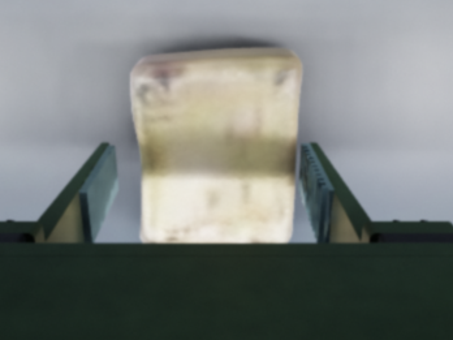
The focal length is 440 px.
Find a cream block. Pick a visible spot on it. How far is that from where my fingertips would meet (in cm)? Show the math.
Where the fingertips would meet: pixel (209, 167), depth ≈ 20.6 cm
Cream block: pixel (224, 123), depth ≈ 19.6 cm
Forward = object depth - fingertip depth = 19.6 - 20.6 = -1.0 cm
Right of the fingertips ≈ 0.7 cm
Down from the fingertips ≈ -2.0 cm
Straight-line distance = sqrt(forward^2 + right^2 + down^2) = sqrt((-1.0)^2 + 0.7^2 + (-2.0)^2) = 2.3 cm
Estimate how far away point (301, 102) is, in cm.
22.0
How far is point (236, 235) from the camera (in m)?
0.219
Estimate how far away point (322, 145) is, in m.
0.228
